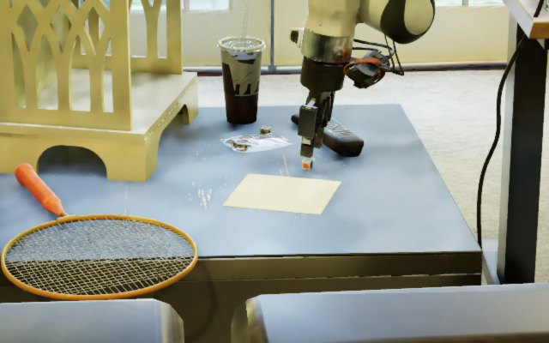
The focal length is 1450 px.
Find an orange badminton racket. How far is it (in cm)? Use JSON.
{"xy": [32, 184], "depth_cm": 240.8}
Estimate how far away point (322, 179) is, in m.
2.52
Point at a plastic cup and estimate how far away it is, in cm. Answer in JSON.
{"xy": [238, 79], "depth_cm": 278.3}
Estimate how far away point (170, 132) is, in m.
2.77
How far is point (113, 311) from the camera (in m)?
1.13
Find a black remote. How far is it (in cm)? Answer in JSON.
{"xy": [347, 139], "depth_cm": 263.4}
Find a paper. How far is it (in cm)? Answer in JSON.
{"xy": [276, 189], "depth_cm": 246.0}
